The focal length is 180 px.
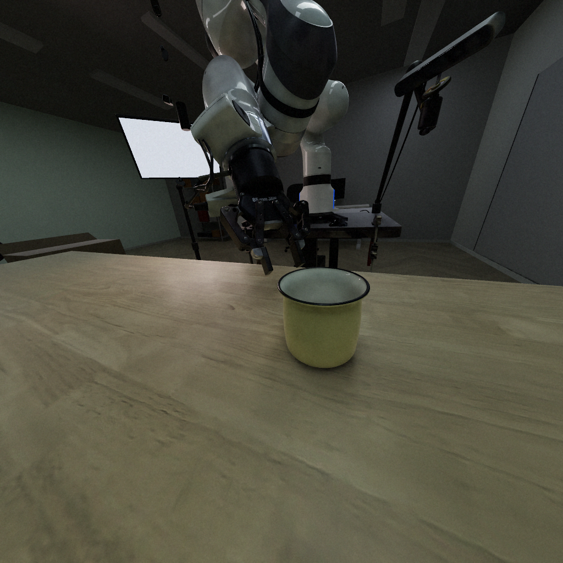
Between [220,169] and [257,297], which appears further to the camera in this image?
[220,169]

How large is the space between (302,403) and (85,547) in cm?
14.8

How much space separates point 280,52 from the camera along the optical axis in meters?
0.23

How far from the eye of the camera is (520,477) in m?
0.11

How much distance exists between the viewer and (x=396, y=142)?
24.02 inches

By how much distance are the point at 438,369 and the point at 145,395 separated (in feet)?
0.98

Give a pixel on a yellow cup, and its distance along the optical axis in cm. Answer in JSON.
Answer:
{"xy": [309, 303], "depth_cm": 15.6}

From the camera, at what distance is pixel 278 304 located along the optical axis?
1.067 feet

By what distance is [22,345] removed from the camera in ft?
0.87

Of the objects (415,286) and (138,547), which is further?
(415,286)

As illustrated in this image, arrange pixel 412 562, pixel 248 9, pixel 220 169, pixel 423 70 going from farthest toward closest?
pixel 220 169 → pixel 423 70 → pixel 248 9 → pixel 412 562

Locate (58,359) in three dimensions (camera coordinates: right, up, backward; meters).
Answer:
(-0.291, -0.101, -0.235)

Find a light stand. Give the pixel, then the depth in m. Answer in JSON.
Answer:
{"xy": [187, 216], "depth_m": 0.935}

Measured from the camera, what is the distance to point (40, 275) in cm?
58.8

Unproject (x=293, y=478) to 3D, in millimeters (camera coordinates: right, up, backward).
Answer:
(8, -131, -120)

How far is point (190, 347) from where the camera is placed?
0.24 meters

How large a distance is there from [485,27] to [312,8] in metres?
0.34

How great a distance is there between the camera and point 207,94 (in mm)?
276

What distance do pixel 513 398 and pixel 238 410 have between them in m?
0.24
